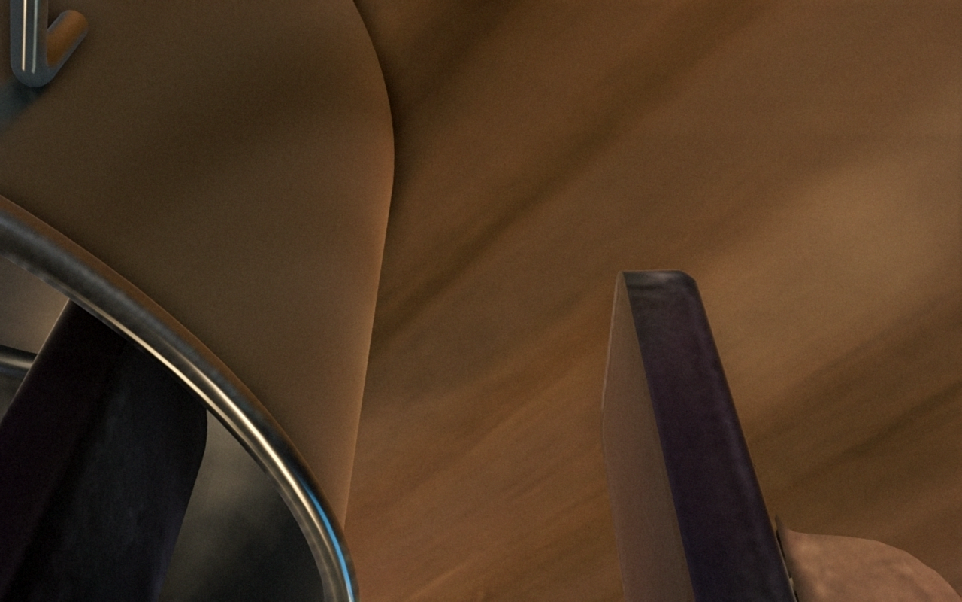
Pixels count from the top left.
The left-right offset of point x=531, y=209 with respect to the end effector is 0.015 m right.
The horizontal offset in the image from the tool tip to point x=876, y=453 is 0.076 m right.
The left-right offset of point x=908, y=318 with respect to the end effector is 0.072 m right.
